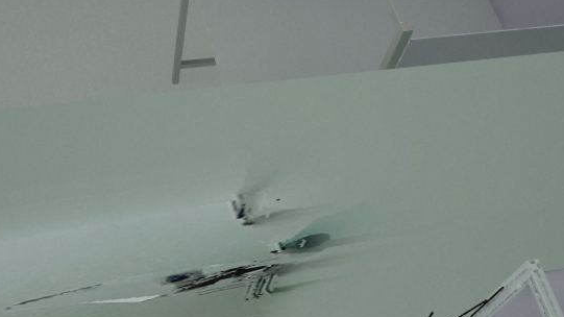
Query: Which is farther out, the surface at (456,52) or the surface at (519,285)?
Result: The surface at (456,52).
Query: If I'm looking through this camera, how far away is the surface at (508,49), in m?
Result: 2.23 m.
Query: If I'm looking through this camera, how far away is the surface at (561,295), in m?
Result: 1.91 m.
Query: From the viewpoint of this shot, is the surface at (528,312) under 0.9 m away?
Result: No.
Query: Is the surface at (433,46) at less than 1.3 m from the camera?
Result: No.
